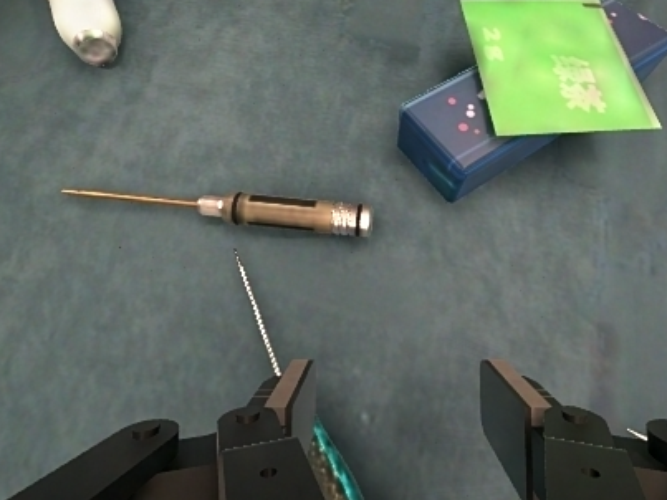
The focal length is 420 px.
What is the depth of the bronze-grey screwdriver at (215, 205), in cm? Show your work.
Physical size ≈ 17.2 cm
Edge pixels: (61, 190), (372, 221)
Size in pixels = √((372 - 61)² + (221 - 190)²) = 313 px
Depth = focal length · physical size / size in pixels = 420 · 17.2 / 313 = 23.1 cm
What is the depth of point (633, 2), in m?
0.312
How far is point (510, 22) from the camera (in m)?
0.240
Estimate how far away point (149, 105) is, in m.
0.269
